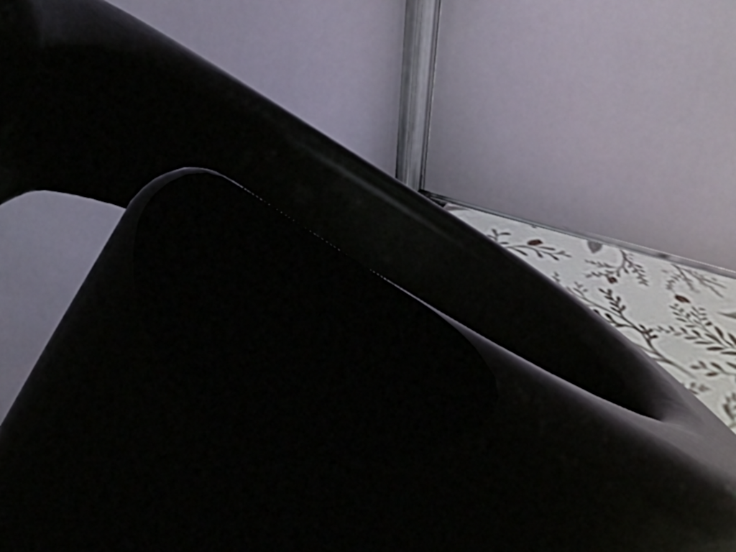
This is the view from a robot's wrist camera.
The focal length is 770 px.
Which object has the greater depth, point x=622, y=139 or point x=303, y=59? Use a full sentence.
From the camera's viewpoint, the farther of point x=622, y=139 and point x=303, y=59 is point x=622, y=139.
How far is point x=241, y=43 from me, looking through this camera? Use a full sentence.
From where the picture was taken, point x=241, y=43 is about 15.3 in away.
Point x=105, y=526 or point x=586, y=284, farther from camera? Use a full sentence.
Of the pair point x=105, y=526 and point x=586, y=284, the one farther out is point x=586, y=284.
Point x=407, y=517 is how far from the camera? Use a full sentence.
From the lens, point x=407, y=517 is about 0.7 in away.
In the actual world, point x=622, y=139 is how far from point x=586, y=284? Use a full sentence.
Between point x=622, y=139 and point x=586, y=284, the distance is 4.4 in.
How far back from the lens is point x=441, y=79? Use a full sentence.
Along the camera's viewing axis, point x=441, y=79 is 22.7 in out.
